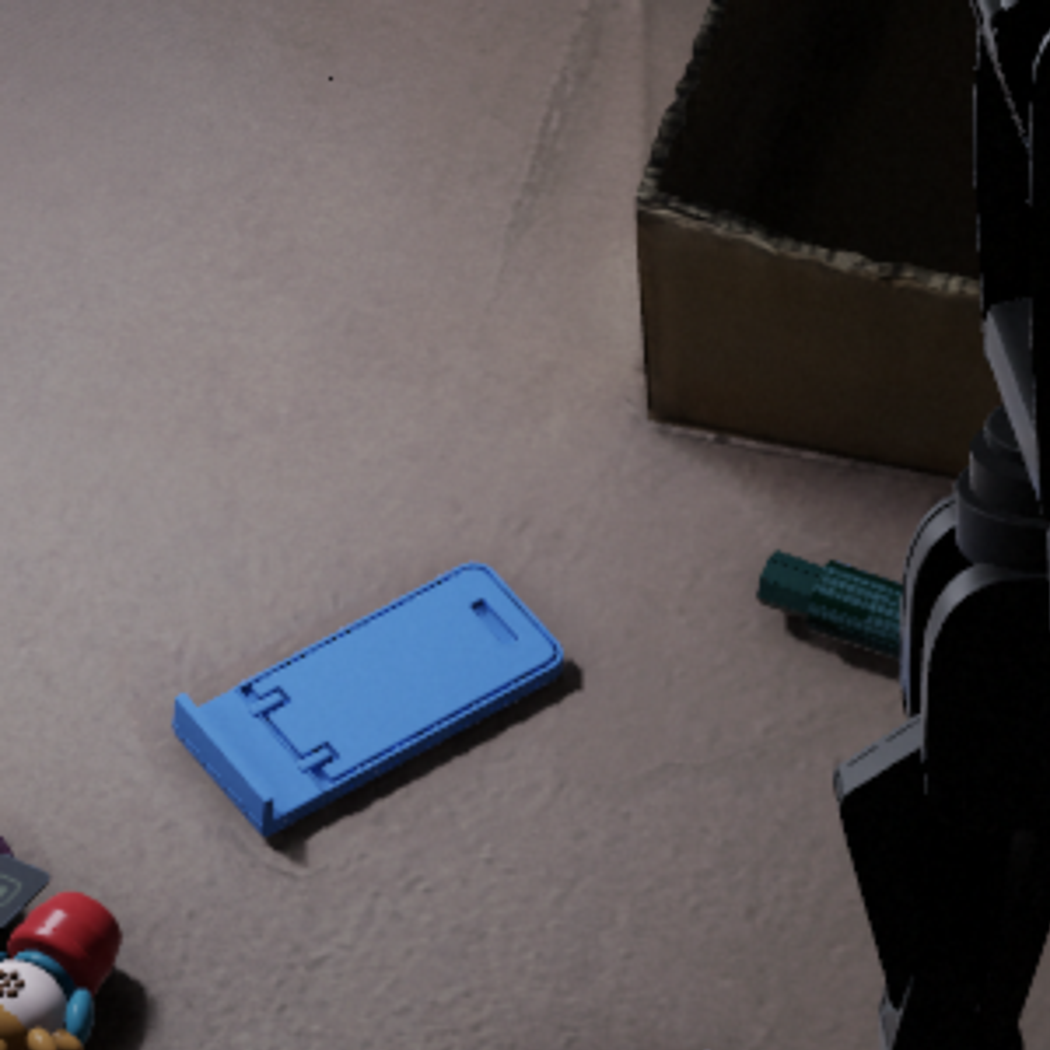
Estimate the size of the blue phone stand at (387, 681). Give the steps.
Real size ≈ 8.1 cm
Edges: (206, 773), (531, 610)
Size in pixels = sqrt((531 - 206)^2 + (773 - 610)^2) = 364 px
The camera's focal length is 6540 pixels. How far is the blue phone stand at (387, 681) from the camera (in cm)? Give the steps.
Distance from the camera = focal length * real size / size in pixels = 6540 * 8.1 / 364 = 145.5 cm
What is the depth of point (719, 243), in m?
1.41
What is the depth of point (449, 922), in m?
1.39
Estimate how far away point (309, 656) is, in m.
1.42
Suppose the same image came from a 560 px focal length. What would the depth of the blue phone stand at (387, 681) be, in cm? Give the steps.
Distance from the camera = focal length * real size / size in pixels = 560 * 8.1 / 364 = 12.5 cm
